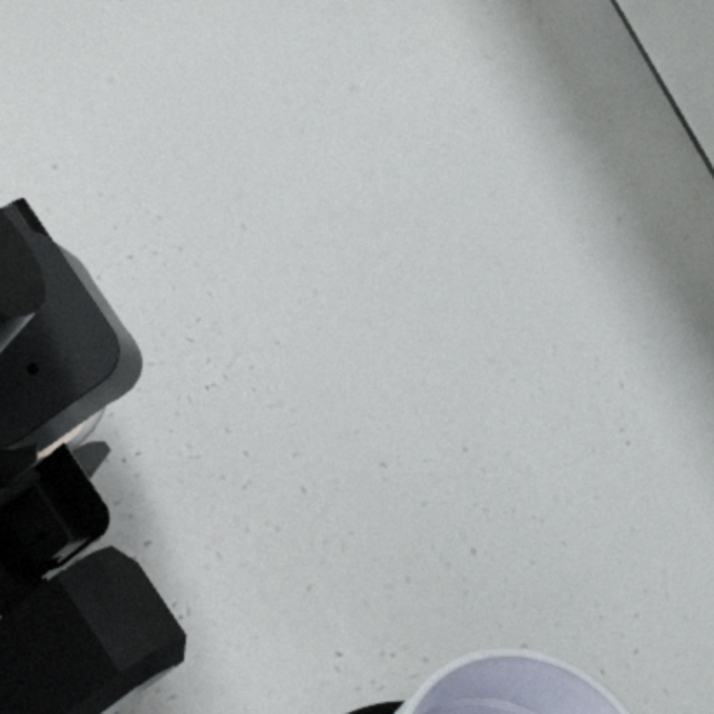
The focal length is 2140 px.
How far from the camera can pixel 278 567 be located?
86.0cm

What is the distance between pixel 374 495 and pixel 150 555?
0.341 ft

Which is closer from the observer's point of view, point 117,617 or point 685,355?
point 117,617

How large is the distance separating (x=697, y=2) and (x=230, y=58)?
0.224 m

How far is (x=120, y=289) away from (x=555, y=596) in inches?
8.82

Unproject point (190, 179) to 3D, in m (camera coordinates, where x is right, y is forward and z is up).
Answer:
(-0.073, 0.942, 0.078)

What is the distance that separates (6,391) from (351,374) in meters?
0.359

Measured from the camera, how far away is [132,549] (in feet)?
2.762

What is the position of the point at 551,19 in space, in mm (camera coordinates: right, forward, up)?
(95, 1064, 165)

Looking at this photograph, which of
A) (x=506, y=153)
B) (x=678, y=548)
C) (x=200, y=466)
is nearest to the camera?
(x=200, y=466)

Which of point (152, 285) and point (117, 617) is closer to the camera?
point (117, 617)

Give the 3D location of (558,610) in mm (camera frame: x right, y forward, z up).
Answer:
(84, 894, -106)

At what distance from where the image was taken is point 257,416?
2.929 ft

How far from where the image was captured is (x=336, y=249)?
95.0 centimetres

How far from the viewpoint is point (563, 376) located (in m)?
0.956

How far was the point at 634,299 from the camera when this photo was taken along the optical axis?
0.992 metres

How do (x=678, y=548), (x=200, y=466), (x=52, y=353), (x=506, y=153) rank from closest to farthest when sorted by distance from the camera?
(x=52, y=353) < (x=200, y=466) < (x=678, y=548) < (x=506, y=153)

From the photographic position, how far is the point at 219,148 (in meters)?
0.956

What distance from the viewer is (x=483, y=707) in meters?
0.721

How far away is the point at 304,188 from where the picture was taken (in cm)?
96.1

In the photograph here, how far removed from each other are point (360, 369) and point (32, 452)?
0.350 m

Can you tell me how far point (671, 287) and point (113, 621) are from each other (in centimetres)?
47.1

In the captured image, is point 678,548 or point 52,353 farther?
point 678,548
